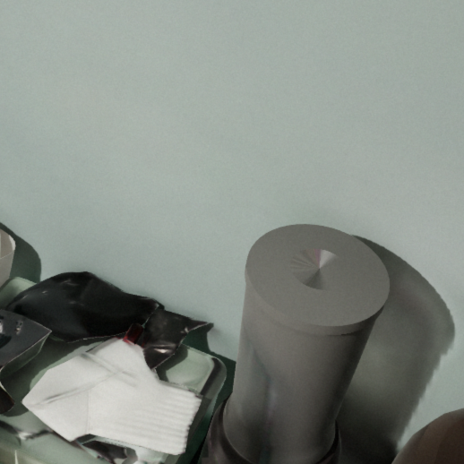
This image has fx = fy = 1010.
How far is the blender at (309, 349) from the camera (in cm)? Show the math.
Real size ≈ 12.9 cm
Edges: (239, 338), (360, 357)
Size in the image = √((360 - 239)² + (357 - 338)²) = 122 px
Distance = focal length × real size / size in the image = 1010 × 12.9 / 122 = 106.8 cm
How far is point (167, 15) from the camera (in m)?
1.07
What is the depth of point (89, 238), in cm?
130.5
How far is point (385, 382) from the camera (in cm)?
125.7
